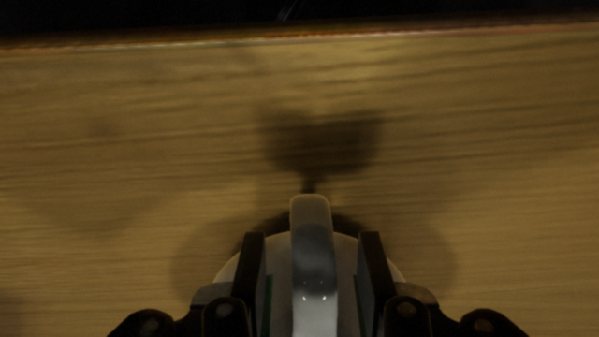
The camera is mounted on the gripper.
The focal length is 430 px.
- How far am I from the surface at (402, 170), measured at the fingertips? Reply in plain English.
- The gap between the jaw tips and the surface at (402, 170) is about 0.075 m.
- At what distance from the camera does the surface at (515, 308) appear? Reply in plain English.
- Relative to the camera, the surface at (515, 308) sits at a depth of 0.287 m.
- how far ahead along the gripper direction is the surface at (340, 238)
Reply in plain English.
- The forward offset of the surface at (340, 238) from the gripper's fingertips along the gripper's axis is 0.046 m.
- By how much, and which way, is the surface at (340, 238) off to the side of the gripper? Reply in plain English.
- The lateral move that lines the hand up with the surface at (340, 238) is 0.016 m to the right.
- up or down, gripper frame, gripper line to the surface at (515, 308), how far
Reply in plain English.
- Aligning the fingers with the surface at (515, 308), as seen in the wrist camera, takes a vertical move of 0.109 m down.
- Is the target, the surface at (515, 308), left or right of where the fingers are? Reply in plain English.
- In the photo, the surface at (515, 308) is found to the right of the gripper.
